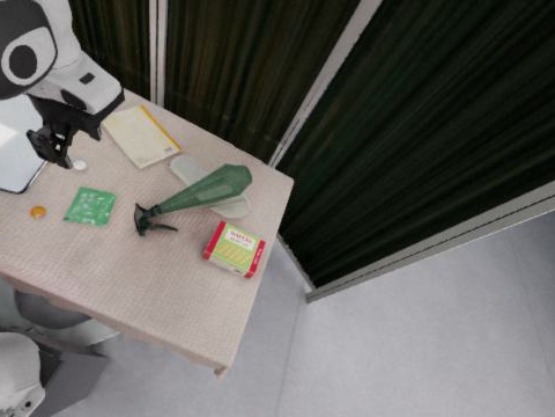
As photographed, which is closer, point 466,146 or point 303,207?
point 466,146

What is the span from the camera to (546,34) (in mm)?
555

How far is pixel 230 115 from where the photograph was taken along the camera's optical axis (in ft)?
3.69

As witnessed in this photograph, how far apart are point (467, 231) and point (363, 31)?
0.65 meters

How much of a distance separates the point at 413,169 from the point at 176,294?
769 millimetres

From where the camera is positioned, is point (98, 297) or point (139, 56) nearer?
point (98, 297)

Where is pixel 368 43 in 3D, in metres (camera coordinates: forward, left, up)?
(0.796, -0.265, 0.489)

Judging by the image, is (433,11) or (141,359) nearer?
(433,11)

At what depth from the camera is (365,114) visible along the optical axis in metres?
0.89

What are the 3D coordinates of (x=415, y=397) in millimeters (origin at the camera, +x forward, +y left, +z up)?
(1510, -761, -1052)

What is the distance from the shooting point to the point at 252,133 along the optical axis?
119.4cm

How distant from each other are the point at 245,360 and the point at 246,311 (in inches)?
29.87

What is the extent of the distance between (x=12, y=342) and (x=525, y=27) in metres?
1.13

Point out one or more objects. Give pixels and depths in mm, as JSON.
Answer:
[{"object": "cream book", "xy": [143, 130], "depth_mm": 792}, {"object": "green packet", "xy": [81, 209], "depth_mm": 614}, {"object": "green spray bottle", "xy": [219, 190], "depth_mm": 713}]

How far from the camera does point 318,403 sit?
129.4 centimetres

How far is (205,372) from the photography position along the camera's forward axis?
3.823 feet

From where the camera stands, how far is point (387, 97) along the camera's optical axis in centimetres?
81.6

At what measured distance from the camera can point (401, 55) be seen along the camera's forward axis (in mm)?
748
